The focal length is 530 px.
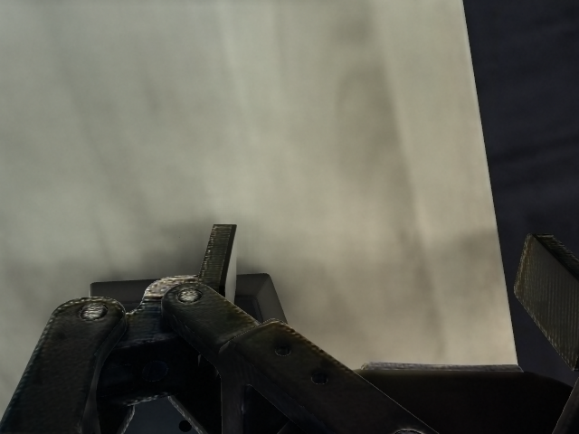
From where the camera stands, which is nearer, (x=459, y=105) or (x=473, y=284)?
(x=459, y=105)

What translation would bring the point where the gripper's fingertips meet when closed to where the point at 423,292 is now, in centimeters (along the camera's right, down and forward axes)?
(1.8, 1.8, 0.2)

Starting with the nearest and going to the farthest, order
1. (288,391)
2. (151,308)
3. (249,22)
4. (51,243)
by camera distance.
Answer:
(288,391)
(151,308)
(249,22)
(51,243)

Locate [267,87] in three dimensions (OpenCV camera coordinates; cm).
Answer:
(-0.6, -3.6, 14.8)

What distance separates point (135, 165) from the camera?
15.5cm

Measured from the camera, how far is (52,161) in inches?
6.04

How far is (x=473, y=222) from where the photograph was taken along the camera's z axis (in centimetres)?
16.6

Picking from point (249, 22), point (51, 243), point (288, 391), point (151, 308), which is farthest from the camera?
point (51, 243)

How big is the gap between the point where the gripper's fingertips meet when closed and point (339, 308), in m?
0.026

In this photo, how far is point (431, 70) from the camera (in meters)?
0.147

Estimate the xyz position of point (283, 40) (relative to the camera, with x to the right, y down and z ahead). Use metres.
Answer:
(-0.002, -0.047, 0.143)

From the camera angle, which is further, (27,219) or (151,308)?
(27,219)

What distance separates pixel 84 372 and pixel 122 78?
0.281ft

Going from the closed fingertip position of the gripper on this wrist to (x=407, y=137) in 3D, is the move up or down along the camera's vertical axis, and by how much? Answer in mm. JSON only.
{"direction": "up", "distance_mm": 29}

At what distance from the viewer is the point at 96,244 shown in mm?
164

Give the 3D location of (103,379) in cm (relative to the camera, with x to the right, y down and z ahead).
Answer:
(-3.8, 3.3, 10.8)

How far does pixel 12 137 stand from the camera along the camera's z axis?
15.0cm

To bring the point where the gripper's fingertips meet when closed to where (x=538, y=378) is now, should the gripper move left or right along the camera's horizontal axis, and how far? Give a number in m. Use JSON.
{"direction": "right", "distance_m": 0.018}

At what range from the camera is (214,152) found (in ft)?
0.506

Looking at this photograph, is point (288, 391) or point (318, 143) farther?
point (318, 143)

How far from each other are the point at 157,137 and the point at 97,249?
1.62 inches

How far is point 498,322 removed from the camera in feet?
0.591

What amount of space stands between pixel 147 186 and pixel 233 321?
0.226 ft

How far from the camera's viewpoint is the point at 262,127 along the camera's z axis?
0.498 feet

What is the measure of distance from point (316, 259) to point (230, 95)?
57 millimetres

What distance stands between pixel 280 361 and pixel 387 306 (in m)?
0.096
